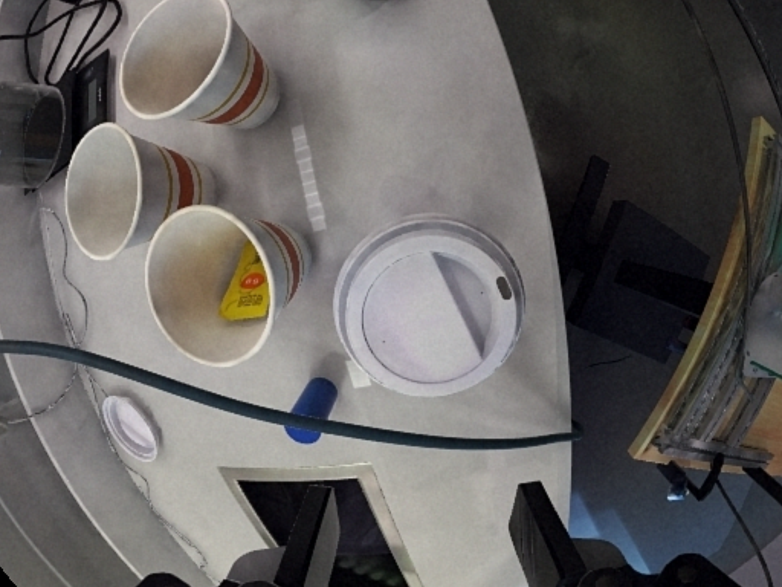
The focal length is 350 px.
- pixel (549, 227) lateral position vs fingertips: 11 cm right
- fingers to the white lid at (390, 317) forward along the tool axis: 7 cm
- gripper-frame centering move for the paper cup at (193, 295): 15 cm left, then 4 cm up
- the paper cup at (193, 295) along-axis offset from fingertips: 12 cm
